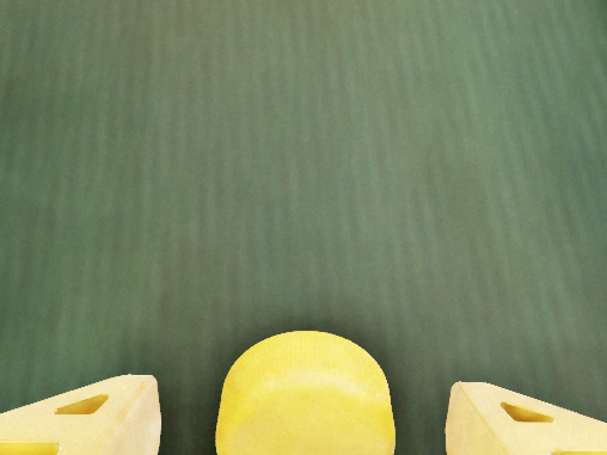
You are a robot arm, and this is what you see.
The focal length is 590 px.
Work out how far the spot at pixel [255, 71] is from the camera's viewpoint.
[A] 14.9 cm
[B] 6.0 cm
[C] 9.4 cm
[D] 3.8 cm
Answer:
A
The spot at pixel [362, 296] closer than 8 cm to the lens?
[A] No
[B] Yes
Answer:
A
What is the depth value of the spot at pixel [408, 145]?
[A] 20.6 cm
[B] 14.1 cm
[C] 6.6 cm
[D] 9.6 cm
Answer:
B
how about the spot at pixel [149, 198], is it farther than 8 cm from the camera
[A] Yes
[B] No
Answer:
A
Find the depth of the spot at pixel [439, 338].
[A] 19.8 cm
[B] 12.4 cm
[C] 7.8 cm
[D] 4.9 cm
Answer:
B
